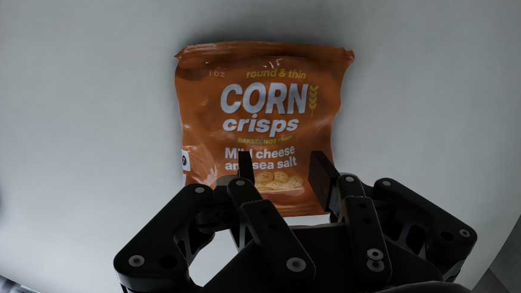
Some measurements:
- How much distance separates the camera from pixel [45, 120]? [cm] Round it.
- 24 centimeters
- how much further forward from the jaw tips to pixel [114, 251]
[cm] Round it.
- 7 centimeters
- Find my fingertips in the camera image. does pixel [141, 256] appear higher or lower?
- lower
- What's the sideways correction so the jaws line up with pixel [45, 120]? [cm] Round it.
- 21 centimeters to the left
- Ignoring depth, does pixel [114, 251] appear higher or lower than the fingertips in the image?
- lower
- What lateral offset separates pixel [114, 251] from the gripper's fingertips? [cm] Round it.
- 17 centimeters to the left
